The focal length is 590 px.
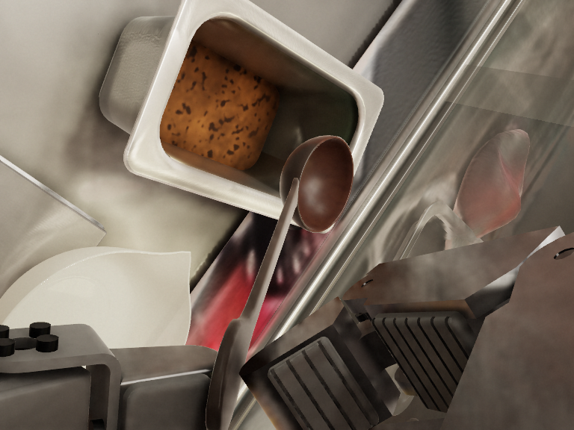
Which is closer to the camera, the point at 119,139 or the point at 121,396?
the point at 121,396

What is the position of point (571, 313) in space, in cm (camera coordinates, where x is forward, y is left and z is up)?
(6.5, -3.1, -1.1)

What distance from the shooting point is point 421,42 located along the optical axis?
49.0 centimetres

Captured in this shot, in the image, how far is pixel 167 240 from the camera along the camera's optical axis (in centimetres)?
46.5

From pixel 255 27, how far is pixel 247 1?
1.5 centimetres

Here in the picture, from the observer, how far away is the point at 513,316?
7.3 centimetres

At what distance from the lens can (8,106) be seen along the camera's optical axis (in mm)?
360

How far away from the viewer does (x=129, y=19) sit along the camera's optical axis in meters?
0.392

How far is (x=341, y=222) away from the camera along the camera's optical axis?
0.439 metres

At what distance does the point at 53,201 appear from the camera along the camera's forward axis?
0.375 metres

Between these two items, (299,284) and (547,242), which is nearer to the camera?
(547,242)

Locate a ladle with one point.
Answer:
(312, 176)

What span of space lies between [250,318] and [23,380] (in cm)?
5.2

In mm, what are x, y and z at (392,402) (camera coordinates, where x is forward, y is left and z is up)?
(123, -22, -39)

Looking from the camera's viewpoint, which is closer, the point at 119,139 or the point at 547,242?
the point at 547,242

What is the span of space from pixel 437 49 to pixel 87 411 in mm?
433

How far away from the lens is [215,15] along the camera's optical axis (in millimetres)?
318
